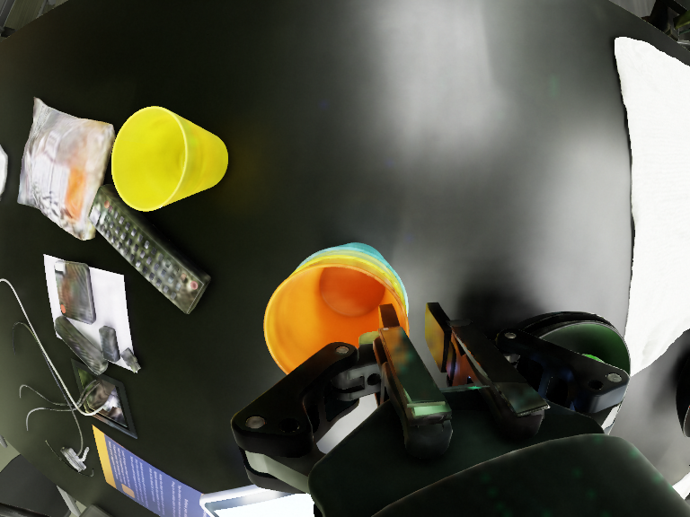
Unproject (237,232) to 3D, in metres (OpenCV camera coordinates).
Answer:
(-0.100, -0.024, 0.291)

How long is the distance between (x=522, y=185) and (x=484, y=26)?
150 mm

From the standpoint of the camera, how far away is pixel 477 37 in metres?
0.23

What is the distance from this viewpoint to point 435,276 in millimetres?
279

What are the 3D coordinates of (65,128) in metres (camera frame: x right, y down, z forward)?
(-0.324, -0.150, 0.258)

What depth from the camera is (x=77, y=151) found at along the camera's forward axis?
26.2 centimetres

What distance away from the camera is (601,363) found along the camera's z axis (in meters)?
0.09

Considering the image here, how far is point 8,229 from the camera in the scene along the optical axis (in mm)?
343

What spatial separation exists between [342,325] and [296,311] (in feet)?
0.15

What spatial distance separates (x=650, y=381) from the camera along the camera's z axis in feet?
0.90

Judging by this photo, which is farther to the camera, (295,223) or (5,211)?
(5,211)

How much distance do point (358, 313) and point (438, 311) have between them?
0.354ft

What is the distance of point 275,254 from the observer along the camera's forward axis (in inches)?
11.48

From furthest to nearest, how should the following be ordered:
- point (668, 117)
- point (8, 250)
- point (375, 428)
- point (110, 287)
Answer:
point (8, 250) > point (110, 287) > point (668, 117) > point (375, 428)

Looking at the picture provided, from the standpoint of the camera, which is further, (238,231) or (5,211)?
(5,211)

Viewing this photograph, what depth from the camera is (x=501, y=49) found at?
0.740ft

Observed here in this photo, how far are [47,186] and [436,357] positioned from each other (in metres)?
0.43
